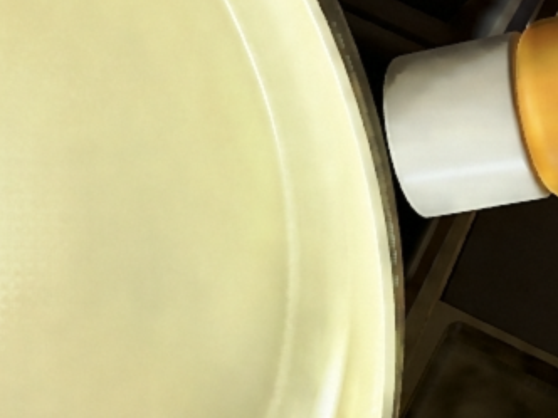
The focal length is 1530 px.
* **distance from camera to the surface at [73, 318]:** 32.4 centimetres.
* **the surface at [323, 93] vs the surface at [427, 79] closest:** The surface at [427, 79].
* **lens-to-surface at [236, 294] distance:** 31.5 centimetres.
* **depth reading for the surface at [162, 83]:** 30.6 centimetres.
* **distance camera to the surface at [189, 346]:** 32.1 centimetres.
